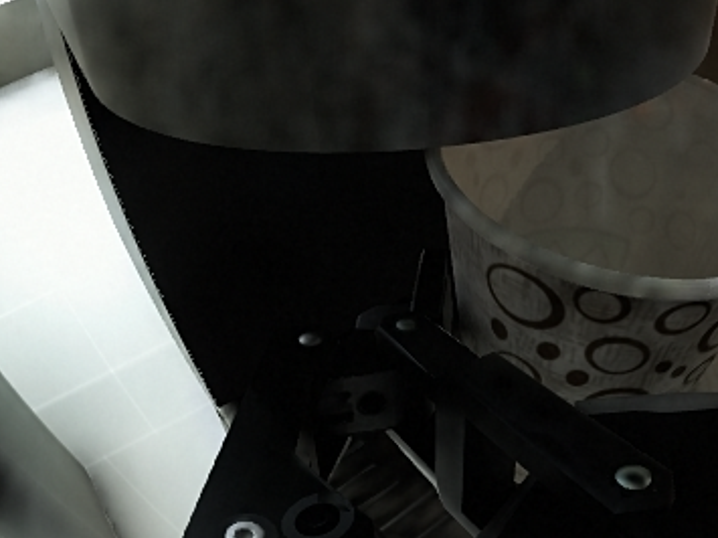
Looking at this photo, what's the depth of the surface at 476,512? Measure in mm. approx. 98 mm
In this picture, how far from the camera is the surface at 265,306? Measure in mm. approx. 216 mm
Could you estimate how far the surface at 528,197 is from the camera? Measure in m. approx. 0.166 m
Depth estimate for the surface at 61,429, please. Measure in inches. approx. 10.8 in
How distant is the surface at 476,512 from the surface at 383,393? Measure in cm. approx. 2.9 cm
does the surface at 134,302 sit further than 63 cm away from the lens no
